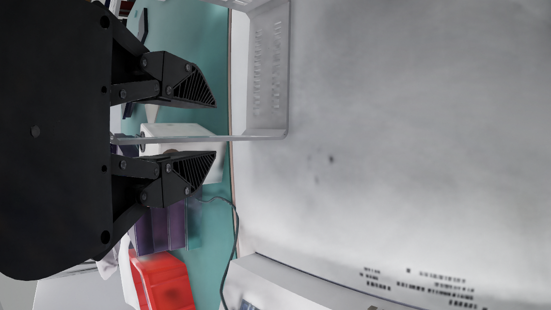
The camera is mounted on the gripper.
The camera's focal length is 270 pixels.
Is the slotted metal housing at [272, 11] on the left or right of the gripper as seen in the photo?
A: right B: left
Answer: A
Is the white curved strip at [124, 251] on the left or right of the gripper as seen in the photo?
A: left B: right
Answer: A
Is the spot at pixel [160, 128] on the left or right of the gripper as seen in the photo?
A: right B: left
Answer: B
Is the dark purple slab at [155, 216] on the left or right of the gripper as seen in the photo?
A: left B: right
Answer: A
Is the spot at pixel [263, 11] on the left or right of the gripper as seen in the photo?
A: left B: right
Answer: B
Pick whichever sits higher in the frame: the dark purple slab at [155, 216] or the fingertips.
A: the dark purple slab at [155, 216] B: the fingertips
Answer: B
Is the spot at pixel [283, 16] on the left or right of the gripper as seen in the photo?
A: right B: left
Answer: A
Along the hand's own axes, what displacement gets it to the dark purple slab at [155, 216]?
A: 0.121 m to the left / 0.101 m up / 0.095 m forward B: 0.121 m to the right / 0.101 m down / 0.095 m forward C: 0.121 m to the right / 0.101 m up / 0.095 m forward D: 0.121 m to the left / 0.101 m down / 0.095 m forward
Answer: D
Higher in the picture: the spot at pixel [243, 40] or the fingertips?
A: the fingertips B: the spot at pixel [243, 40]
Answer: B
